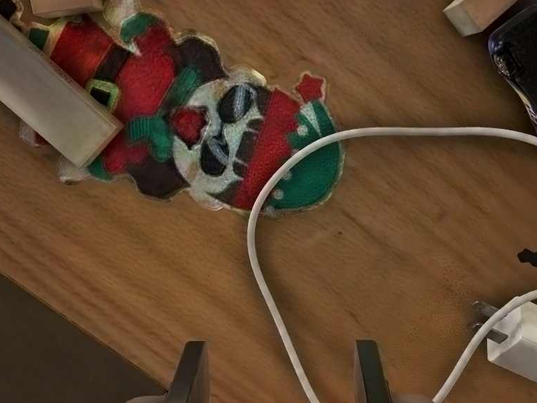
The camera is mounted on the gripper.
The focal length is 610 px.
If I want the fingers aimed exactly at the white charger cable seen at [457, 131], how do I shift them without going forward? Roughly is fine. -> Right 0.08 metres / up 0.06 metres.
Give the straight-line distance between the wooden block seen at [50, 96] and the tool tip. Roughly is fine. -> 0.15 metres.
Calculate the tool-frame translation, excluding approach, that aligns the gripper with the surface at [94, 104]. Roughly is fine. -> Left 0.08 metres / up 0.07 metres.
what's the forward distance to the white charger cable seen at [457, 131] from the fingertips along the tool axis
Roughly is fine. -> 0.09 metres.
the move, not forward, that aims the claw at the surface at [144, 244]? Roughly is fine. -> Left 0.07 metres / up 0.01 metres.
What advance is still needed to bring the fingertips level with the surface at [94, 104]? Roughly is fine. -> 0.09 metres.
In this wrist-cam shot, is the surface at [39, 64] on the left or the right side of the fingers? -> Left.
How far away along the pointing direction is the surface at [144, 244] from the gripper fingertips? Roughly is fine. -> 0.09 metres.
